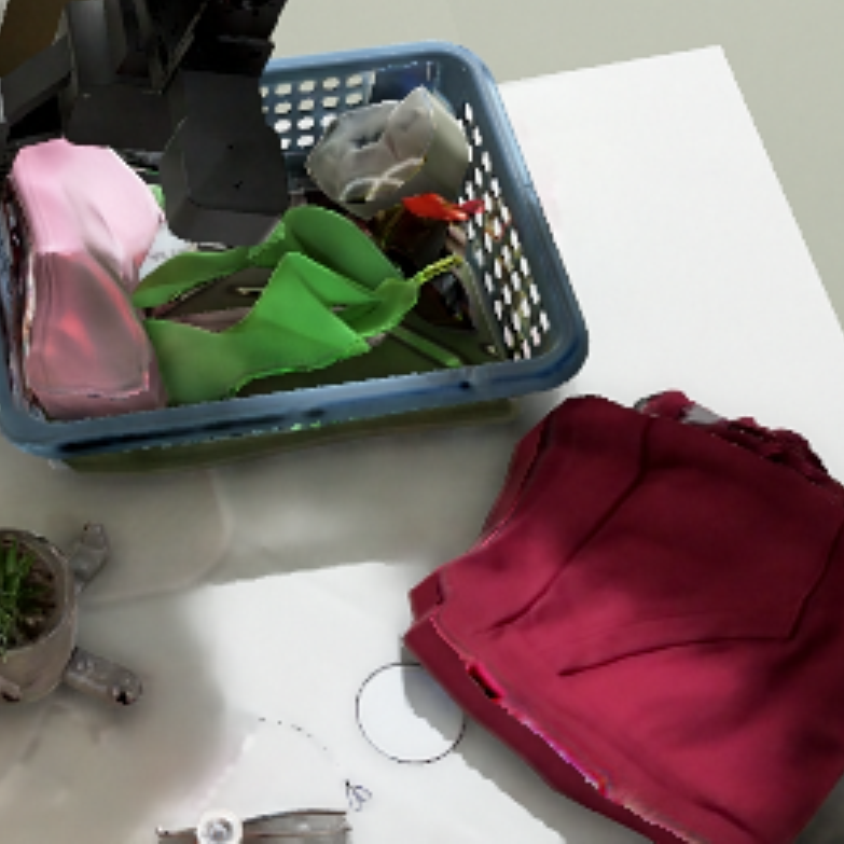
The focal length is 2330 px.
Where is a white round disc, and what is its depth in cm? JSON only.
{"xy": [425, 709], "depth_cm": 111.7}
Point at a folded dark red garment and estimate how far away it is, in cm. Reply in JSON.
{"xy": [658, 687], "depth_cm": 108.8}
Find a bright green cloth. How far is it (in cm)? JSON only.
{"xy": [344, 257], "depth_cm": 118.7}
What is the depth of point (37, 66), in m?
1.09
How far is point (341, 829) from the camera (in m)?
1.08
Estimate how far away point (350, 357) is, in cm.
119.6
